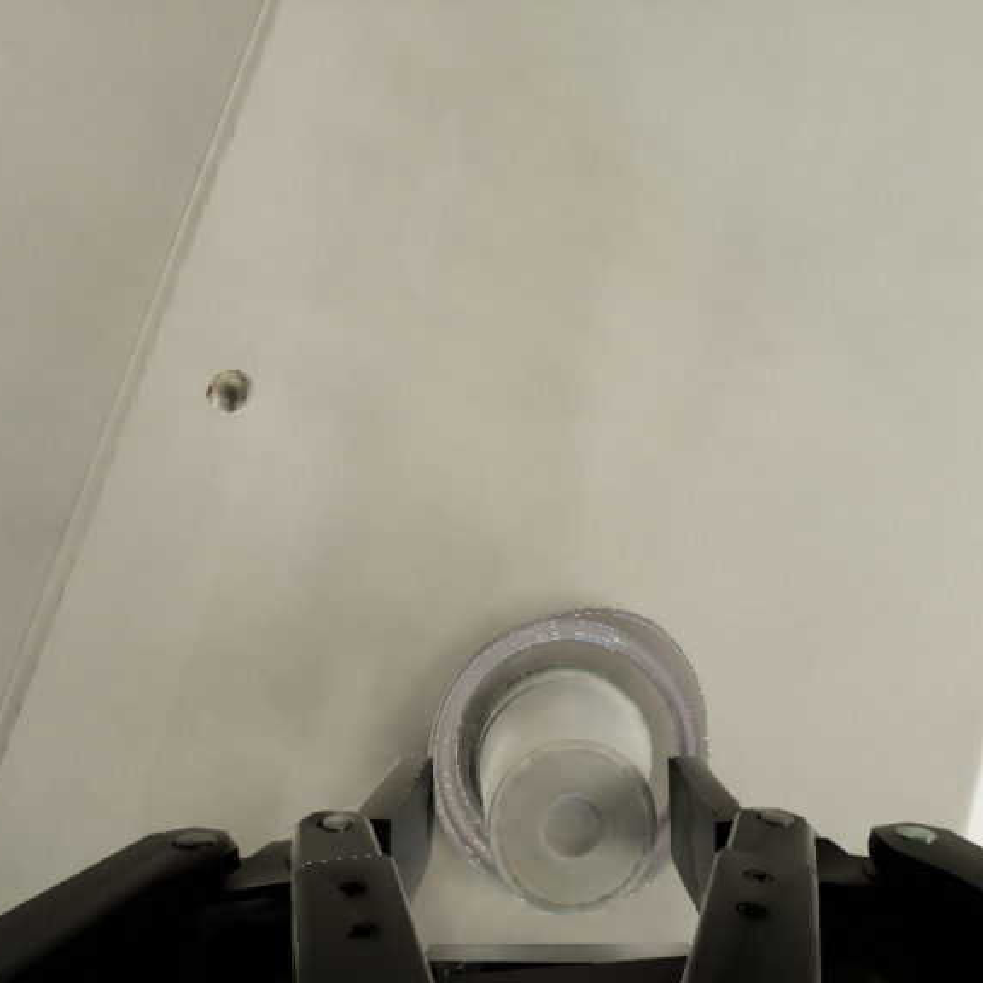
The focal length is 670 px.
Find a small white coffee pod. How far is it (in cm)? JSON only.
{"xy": [535, 789], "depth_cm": 14.5}
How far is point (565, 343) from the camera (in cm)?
21.5
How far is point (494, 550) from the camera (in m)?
0.209
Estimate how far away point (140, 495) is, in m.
0.212
